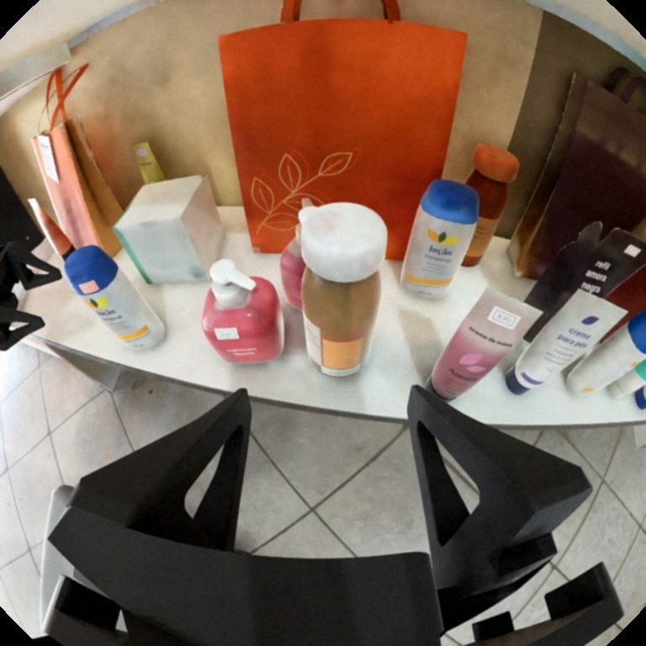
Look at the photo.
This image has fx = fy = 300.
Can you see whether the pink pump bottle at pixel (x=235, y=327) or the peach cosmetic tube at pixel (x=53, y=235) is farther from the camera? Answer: The peach cosmetic tube.
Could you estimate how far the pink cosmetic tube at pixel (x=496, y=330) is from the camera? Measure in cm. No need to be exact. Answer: Approx. 16 cm.
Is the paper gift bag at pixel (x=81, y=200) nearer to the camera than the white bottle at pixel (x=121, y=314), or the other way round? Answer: The white bottle.
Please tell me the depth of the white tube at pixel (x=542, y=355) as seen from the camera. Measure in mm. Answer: Approx. 205 mm.
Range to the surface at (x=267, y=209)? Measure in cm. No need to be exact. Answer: Approx. 32 cm.
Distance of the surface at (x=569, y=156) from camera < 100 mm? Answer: No.
